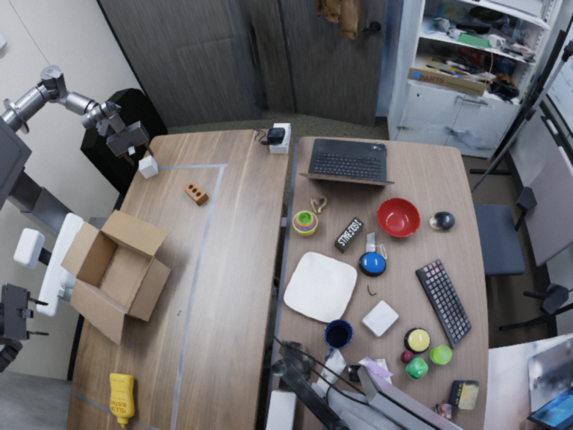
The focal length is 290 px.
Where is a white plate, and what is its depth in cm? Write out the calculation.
Position in the image: (325, 275)
Edge pixels: (293, 274), (349, 300)
Size in pixels = √((349 − 293)² + (300 − 274)²) = 62 px
Actual size ≈ 20.2 cm
Depth = focal length × actual size / size in pixels = 290 × 20.2 / 62 = 94.5 cm
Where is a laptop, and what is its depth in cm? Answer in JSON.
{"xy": [369, 169], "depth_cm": 111.3}
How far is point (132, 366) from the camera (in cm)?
78.5
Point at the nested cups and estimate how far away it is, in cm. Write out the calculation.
Position in the image: (306, 217)
Edge pixels: (296, 213), (314, 230)
Size in pixels = √((314 − 296)² + (230 − 213)²) = 25 px
Actual size ≈ 8.2 cm
Depth = focal length × actual size / size in pixels = 290 × 8.2 / 25 = 95.1 cm
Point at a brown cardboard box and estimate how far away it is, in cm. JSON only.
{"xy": [128, 276], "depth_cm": 95.5}
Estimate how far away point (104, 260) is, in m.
0.972
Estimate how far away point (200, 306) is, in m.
0.876
